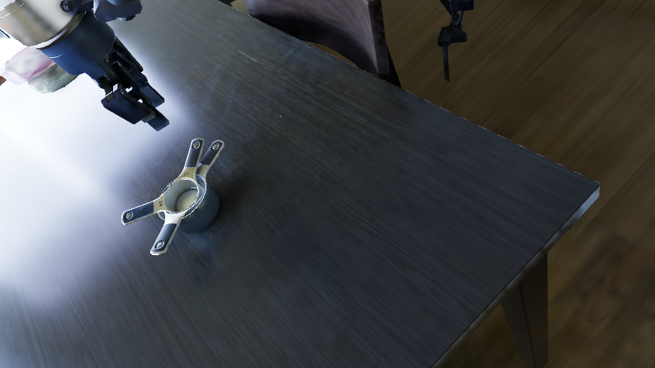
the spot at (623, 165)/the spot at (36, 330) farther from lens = the spot at (623, 165)
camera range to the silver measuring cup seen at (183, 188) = 733 mm
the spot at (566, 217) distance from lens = 519 mm
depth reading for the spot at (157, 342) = 622 mm
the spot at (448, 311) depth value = 506 mm
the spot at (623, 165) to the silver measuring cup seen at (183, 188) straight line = 1209 mm
